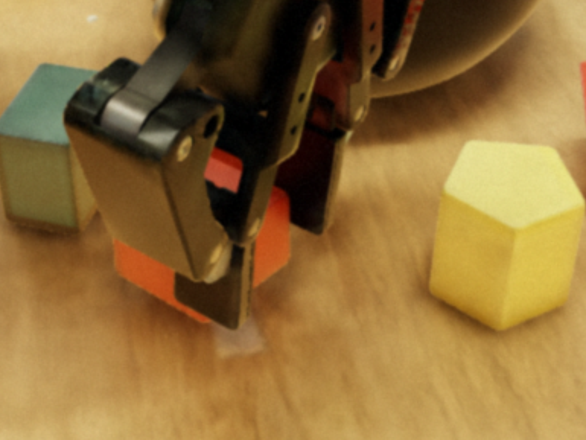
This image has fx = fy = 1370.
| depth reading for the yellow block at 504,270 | 389mm |
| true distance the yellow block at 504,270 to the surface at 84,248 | 133mm |
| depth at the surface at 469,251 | 395mm |
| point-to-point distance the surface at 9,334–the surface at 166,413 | 57mm |
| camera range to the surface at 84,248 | 431mm |
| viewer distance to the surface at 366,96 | 374mm |
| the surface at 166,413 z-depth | 380mm |
